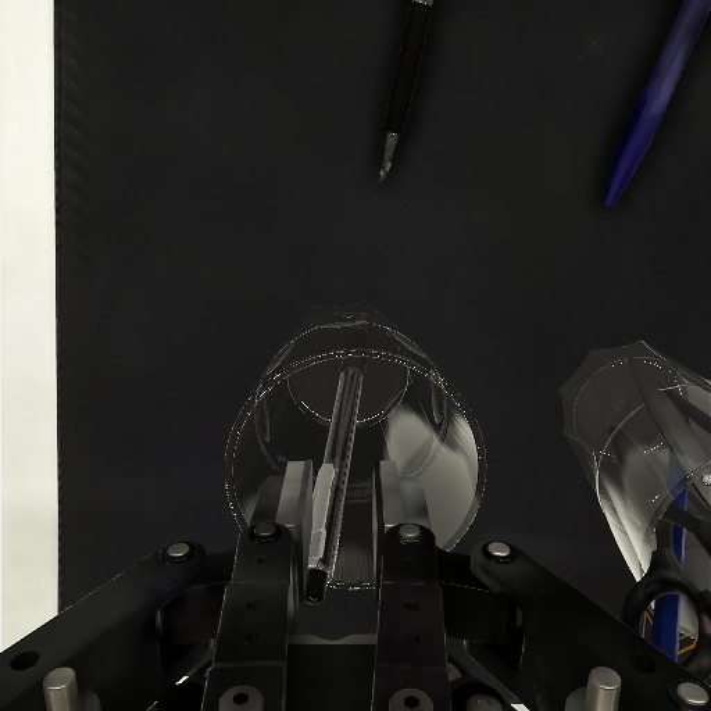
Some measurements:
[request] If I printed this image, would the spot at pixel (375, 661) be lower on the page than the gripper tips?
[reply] Yes.
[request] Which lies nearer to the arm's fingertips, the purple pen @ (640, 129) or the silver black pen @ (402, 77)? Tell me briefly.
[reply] the silver black pen
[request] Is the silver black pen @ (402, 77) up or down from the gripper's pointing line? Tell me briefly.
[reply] Shift up.
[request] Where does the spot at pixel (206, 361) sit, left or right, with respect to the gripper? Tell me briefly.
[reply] Pretty sure it's left.
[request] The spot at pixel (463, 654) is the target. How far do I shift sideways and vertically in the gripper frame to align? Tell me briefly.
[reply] Go 6.2 centimeters right and 17.4 centimeters down.
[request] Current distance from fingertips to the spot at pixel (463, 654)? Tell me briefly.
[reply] Close to 23.0 centimeters.
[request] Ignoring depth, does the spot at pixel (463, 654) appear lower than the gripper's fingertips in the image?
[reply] Yes.
